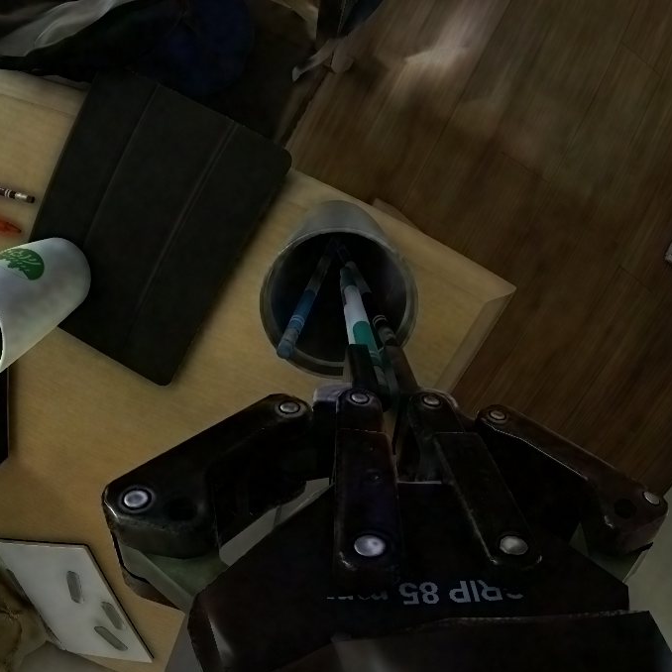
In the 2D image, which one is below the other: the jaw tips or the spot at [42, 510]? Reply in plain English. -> The spot at [42, 510] appears below the jaw tips in the 2D image.
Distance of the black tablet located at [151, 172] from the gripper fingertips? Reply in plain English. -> roughly 30.7 cm
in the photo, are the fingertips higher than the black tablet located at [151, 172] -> no
